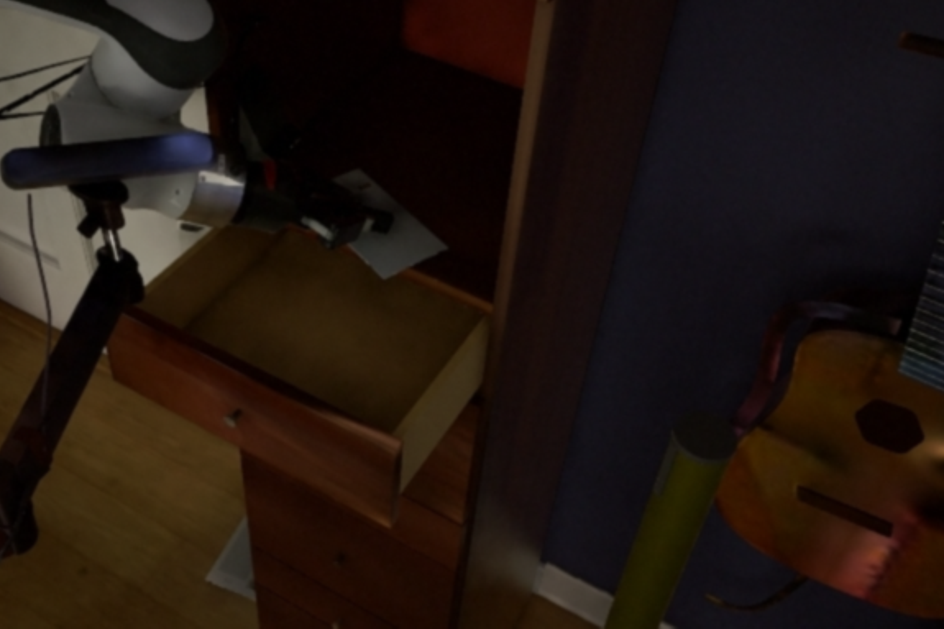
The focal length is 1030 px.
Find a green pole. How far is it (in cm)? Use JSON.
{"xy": [701, 457], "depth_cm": 105.0}
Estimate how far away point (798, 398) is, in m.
1.277
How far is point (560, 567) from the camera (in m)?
1.983
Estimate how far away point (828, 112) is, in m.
1.171
